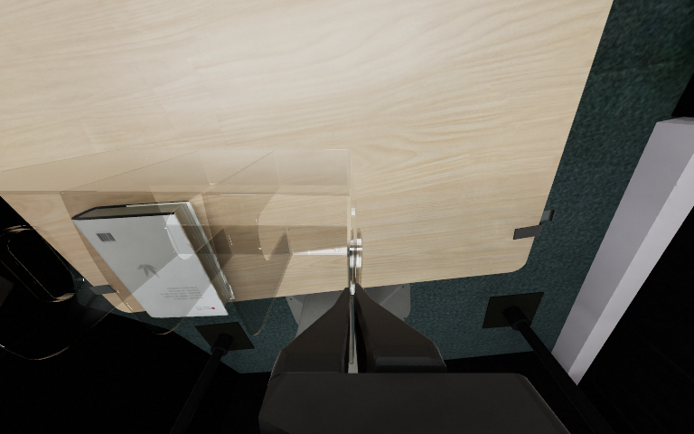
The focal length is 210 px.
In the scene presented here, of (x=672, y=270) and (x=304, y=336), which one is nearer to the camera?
(x=304, y=336)

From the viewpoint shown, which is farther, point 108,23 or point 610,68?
point 610,68

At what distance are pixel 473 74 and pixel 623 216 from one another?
4.655 ft

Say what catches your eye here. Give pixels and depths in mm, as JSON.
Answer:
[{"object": "transparent book stand", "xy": [120, 256], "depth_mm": 143}]

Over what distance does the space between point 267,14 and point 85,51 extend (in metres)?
0.206

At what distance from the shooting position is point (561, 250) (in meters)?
1.156

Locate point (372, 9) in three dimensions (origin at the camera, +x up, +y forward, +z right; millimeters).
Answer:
(208, 212, 26)

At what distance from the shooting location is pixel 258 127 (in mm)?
266

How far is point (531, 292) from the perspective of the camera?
1317 mm

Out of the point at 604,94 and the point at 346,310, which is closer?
the point at 346,310

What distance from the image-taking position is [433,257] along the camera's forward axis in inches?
14.43

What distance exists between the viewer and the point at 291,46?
227 mm

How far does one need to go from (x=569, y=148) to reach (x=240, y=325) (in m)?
2.082

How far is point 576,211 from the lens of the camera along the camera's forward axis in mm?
1039

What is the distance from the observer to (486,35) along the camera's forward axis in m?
0.222

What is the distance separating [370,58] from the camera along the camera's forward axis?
232 mm

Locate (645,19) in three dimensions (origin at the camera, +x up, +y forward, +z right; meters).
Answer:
(0.648, 0.695, 0.980)

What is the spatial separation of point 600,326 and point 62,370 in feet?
9.997
